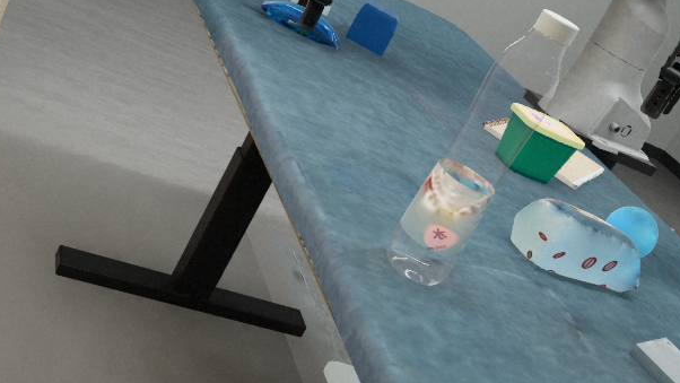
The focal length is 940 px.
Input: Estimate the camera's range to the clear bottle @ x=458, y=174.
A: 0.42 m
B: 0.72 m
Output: B
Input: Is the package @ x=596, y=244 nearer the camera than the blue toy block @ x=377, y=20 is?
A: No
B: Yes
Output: B
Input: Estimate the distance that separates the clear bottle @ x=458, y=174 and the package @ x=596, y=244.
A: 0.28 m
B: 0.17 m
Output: A
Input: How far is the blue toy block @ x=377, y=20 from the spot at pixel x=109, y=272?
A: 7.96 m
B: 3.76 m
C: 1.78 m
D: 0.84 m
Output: D
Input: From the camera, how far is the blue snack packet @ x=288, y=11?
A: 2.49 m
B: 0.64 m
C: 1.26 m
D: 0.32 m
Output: C
